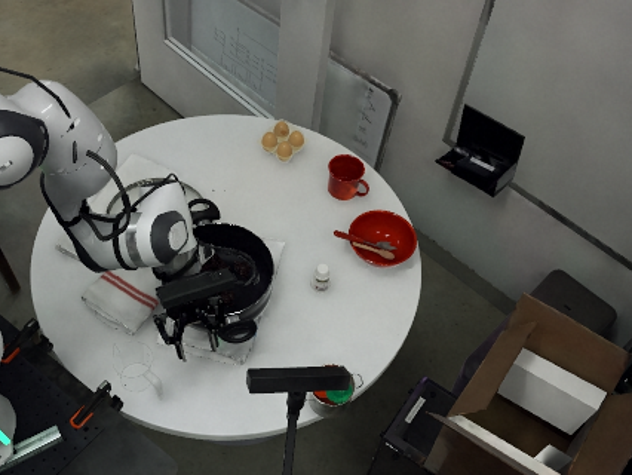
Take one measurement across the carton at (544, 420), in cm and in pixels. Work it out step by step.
Actual size ≈ 33.2 cm
Edges: (471, 377), (624, 467)
Size in the image = √((624 - 471)² + (467 - 377)²) = 178 px
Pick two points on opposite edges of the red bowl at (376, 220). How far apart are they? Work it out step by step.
Actual size ≈ 15.3 cm
Edges: (359, 215), (404, 261)
Size in the image = √((404 - 359)² + (261 - 215)²) = 64 px
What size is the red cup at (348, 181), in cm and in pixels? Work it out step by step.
Actual size ≈ 11.4 cm
Edges: (348, 154), (348, 200)
Size in the image = 200 - 154 = 46 px
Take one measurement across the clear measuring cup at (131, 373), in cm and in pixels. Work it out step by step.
Actual size ≈ 7.0 cm
Edges: (118, 377), (152, 367)
Size in the image = √((152 - 118)² + (377 - 367)²) = 35 px
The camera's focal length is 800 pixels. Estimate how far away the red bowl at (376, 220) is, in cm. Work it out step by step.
Depth = focal length × actual size / size in the image = 800 × 15.3 / 64 = 191.2 cm
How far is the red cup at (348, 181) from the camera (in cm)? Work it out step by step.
Depth = focal length × actual size / size in the image = 800 × 11.4 / 46 = 198.3 cm
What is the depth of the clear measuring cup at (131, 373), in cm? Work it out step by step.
Depth = focal length × actual size / size in the image = 800 × 7.0 / 35 = 160.0 cm
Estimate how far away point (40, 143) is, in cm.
103.0
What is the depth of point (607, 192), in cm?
208.0
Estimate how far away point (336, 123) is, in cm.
269.8
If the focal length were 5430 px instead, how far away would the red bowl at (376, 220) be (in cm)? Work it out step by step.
Depth = focal length × actual size / size in the image = 5430 × 15.3 / 64 = 1298.1 cm
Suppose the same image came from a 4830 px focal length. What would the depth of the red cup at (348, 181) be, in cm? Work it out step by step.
Depth = focal length × actual size / size in the image = 4830 × 11.4 / 46 = 1197.0 cm
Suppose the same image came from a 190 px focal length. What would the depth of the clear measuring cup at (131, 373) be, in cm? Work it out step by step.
Depth = focal length × actual size / size in the image = 190 × 7.0 / 35 = 38.0 cm
